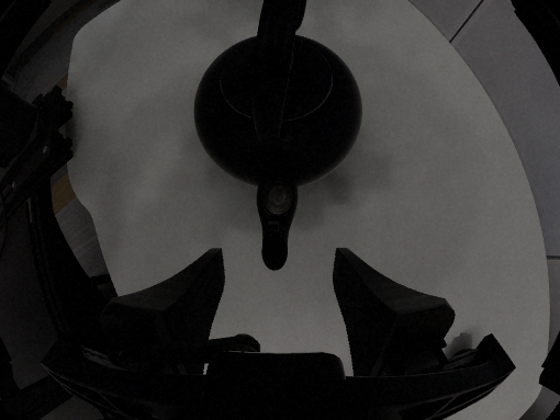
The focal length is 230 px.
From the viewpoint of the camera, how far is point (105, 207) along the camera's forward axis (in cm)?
21.3

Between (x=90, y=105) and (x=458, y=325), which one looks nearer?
(x=458, y=325)

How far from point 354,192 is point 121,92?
1.017ft

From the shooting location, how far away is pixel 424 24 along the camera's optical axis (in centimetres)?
24.2

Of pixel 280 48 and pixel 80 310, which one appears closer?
pixel 280 48

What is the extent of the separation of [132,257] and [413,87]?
1.230 feet

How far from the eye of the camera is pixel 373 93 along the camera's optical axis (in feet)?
0.736

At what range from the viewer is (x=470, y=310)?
19.6 cm

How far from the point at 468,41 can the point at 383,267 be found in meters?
0.371

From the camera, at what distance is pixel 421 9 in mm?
247

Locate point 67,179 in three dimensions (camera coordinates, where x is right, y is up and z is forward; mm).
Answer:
(-1290, 186, 998)

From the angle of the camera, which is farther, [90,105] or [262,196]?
[90,105]

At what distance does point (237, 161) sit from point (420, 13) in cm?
41.5

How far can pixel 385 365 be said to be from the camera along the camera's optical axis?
2.28 inches

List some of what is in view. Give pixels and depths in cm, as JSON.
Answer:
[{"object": "black teapot", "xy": [220, 128], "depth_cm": 13.7}]

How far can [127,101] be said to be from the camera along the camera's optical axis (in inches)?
8.96

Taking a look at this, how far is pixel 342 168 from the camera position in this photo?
0.705 feet

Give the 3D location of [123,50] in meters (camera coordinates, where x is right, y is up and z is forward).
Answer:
(-0.237, 0.241, 0.240)
